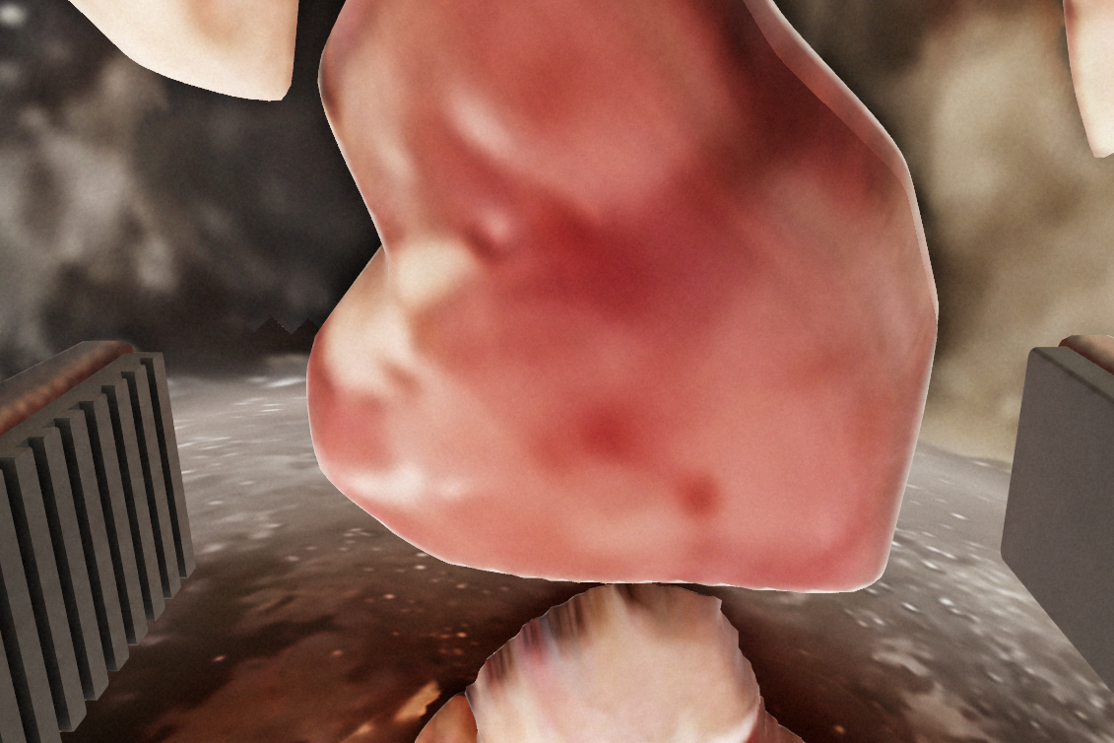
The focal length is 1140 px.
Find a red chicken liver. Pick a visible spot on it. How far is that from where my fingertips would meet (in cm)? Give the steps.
Where the fingertips would meet: pixel (597, 416), depth ~ 11.4 cm
Red chicken liver: pixel (658, 193), depth ~ 10.3 cm
Forward = object depth - fingertip depth = 10.3 - 11.4 = -1.1 cm
Right of the fingertips ~ 0.6 cm
Down from the fingertips ~ -1.9 cm
Straight-line distance = sqrt(forward**2 + right**2 + down**2) = sqrt((-1.1)**2 + 0.6**2 + (-1.9)**2) = 2.3 cm
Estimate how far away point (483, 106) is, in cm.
10.0
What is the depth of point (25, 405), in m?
0.08
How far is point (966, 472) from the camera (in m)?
0.16
